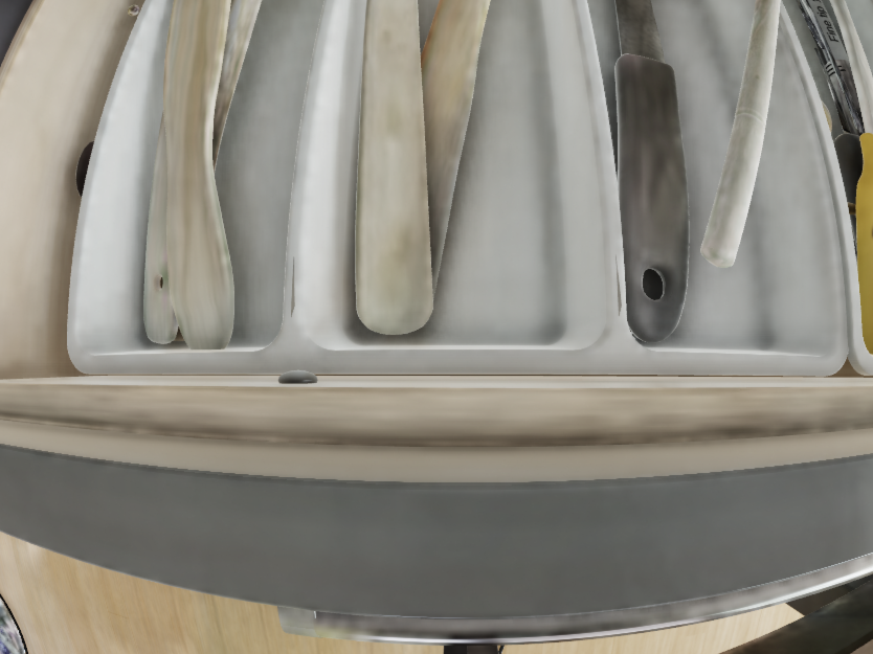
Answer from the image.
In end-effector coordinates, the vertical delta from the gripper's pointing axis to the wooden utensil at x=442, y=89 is 16.0 centimeters up.
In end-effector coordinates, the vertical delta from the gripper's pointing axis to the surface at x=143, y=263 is 10.3 centimeters up.
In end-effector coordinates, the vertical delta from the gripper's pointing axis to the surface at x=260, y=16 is 23.1 centimeters up.
